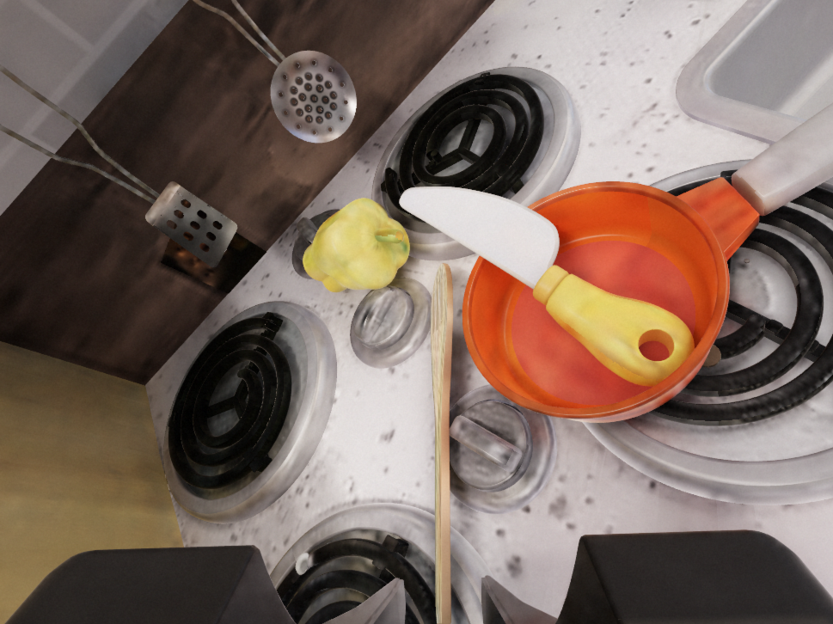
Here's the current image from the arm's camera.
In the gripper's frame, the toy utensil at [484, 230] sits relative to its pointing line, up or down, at 3.6 inches up.
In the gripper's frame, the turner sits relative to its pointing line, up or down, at 3.9 inches up.
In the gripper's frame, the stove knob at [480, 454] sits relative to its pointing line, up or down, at 0.4 inches up.
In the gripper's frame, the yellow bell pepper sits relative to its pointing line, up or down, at 3.1 inches up.
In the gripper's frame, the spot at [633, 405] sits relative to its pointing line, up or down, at 2.2 inches up.
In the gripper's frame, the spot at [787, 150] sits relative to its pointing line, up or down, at 4.9 inches up.
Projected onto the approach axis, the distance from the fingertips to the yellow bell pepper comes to 5.3 inches.
